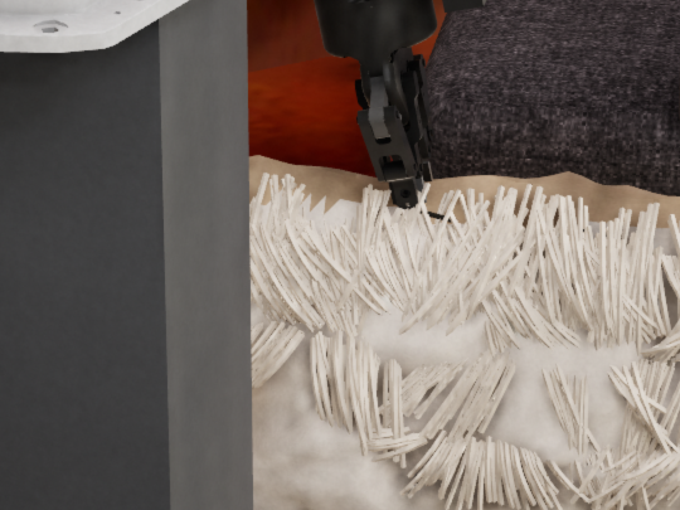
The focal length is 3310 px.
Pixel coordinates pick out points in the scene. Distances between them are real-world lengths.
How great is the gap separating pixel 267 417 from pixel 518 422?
17.2 centimetres

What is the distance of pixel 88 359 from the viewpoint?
1717 mm

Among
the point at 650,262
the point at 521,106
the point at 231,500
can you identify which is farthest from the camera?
the point at 521,106

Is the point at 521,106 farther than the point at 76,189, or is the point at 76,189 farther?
the point at 521,106

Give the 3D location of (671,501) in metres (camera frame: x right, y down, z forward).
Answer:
(0.214, 0.159, 2.138)

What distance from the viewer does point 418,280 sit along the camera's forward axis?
212.3 cm

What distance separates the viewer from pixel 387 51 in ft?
6.892

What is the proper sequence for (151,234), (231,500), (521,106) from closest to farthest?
1. (151,234)
2. (231,500)
3. (521,106)

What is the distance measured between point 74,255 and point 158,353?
2.61 inches

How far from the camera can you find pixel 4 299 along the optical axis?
5.635 feet

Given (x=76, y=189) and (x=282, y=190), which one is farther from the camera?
(x=282, y=190)

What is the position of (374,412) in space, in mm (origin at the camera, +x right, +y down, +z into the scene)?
(22, 102, 2139)

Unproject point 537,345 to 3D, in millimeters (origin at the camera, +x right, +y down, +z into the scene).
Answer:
(126, 58, 2119)

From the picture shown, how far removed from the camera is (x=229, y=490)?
1841 mm

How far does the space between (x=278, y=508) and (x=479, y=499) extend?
144mm

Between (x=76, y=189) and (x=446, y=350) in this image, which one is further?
(x=446, y=350)

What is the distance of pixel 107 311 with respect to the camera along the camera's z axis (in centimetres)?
170.3

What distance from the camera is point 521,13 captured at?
249.6 centimetres

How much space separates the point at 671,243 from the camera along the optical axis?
6.968ft

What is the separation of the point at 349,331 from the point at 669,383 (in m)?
0.208

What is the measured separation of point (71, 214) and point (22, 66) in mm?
82

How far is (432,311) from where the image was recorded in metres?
2.122

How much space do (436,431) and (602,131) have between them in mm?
306
